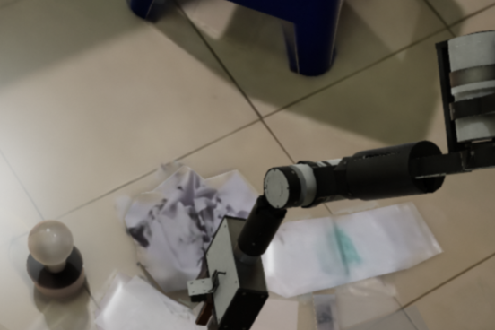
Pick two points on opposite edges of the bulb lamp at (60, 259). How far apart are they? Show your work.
Physical span ≈ 8.3 cm
Edges: (27, 259), (82, 259)
Span in pixels = 82 - 27 = 55 px
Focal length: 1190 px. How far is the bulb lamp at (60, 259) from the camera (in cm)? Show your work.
Distance from the camera = focal length × physical span / span in pixels = 1190 × 8.3 / 55 = 179.6 cm
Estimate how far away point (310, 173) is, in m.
1.544
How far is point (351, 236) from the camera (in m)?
1.956
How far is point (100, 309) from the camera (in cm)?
185.0
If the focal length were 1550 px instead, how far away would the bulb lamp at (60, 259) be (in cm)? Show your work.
Distance from the camera = focal length × physical span / span in pixels = 1550 × 8.3 / 55 = 233.9 cm
